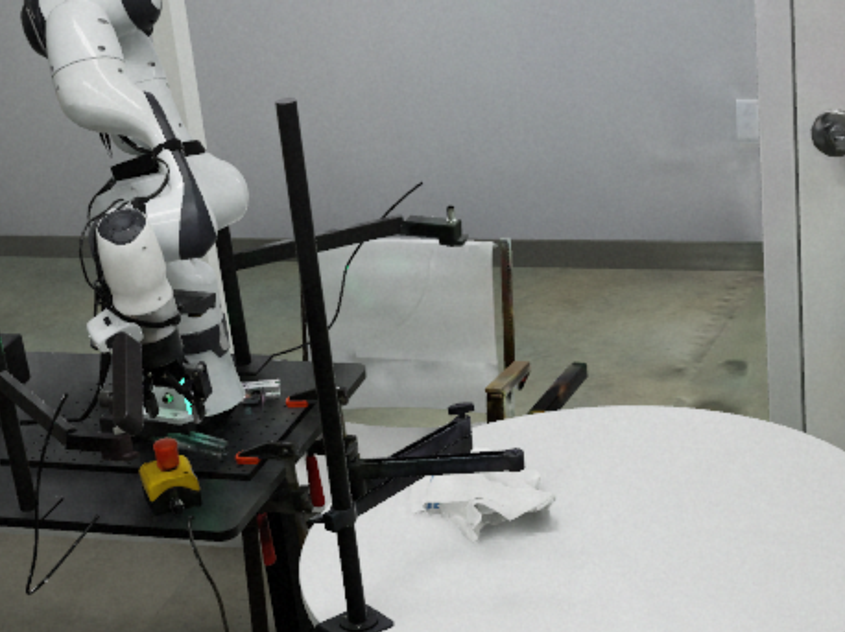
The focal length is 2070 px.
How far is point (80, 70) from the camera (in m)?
3.00
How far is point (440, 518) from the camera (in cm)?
319.4
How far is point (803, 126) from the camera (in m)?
3.85
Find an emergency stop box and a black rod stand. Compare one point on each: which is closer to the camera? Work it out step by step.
Emergency stop box: pixel (166, 478), depth ≈ 312.1 cm
Black rod stand: pixel (290, 140), depth ≈ 261.9 cm
Comparison: 261.9 < 312.1
Answer: black rod stand
